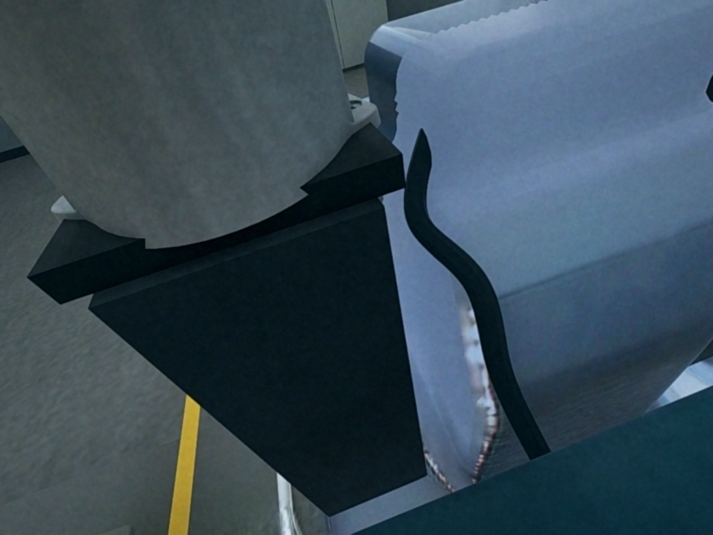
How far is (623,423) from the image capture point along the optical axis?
3.22 inches

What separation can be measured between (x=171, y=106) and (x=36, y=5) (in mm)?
41

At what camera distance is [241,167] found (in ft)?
0.454

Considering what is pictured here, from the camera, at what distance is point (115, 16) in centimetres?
10.5

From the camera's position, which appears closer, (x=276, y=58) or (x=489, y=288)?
(x=276, y=58)

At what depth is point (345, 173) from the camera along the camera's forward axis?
0.156 m

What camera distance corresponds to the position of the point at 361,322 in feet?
0.695

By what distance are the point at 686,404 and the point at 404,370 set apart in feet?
0.636

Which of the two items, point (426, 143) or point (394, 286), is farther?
point (426, 143)

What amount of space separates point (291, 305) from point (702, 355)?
0.607 meters

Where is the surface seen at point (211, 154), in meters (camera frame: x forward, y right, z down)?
(0.132, -0.056, -0.043)

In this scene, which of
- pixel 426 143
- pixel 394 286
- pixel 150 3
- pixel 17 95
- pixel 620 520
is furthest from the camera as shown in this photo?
pixel 426 143

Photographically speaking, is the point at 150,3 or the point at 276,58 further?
the point at 276,58

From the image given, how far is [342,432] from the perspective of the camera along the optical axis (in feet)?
0.986

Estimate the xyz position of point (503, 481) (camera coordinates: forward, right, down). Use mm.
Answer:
(77, 33, 48)

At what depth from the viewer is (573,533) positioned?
68 mm

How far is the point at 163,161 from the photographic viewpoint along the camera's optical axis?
0.130 meters

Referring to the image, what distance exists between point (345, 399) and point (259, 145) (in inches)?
7.89

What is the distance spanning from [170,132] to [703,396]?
176 millimetres

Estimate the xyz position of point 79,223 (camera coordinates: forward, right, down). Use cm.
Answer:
(17.0, -13.8, -2.2)

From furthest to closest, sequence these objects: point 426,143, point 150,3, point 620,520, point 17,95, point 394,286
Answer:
1. point 426,143
2. point 394,286
3. point 17,95
4. point 150,3
5. point 620,520

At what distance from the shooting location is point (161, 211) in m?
0.140

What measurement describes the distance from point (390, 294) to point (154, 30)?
156 millimetres
